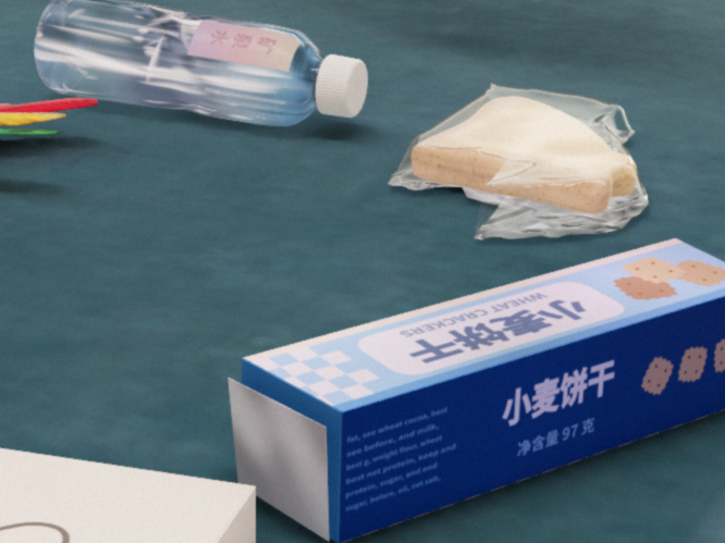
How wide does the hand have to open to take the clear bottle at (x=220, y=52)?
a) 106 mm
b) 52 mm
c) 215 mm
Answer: b
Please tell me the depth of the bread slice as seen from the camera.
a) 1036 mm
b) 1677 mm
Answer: a
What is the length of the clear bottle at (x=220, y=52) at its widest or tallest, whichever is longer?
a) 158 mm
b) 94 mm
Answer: a
